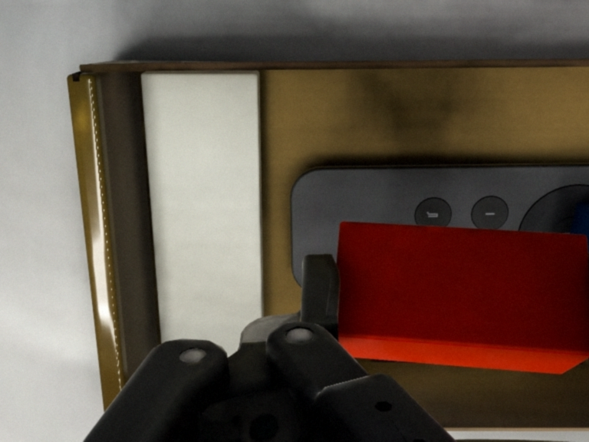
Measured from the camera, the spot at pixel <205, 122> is 0.222 meters away.
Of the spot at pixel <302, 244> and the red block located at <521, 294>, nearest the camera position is the red block located at <521, 294>.
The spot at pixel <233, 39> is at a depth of 0.225 meters.
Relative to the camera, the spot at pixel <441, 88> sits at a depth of 0.227 meters.
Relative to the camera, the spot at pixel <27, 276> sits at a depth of 0.255 meters.
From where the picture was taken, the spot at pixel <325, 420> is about 0.096 meters away.
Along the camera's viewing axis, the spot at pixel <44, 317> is 0.261 meters out.
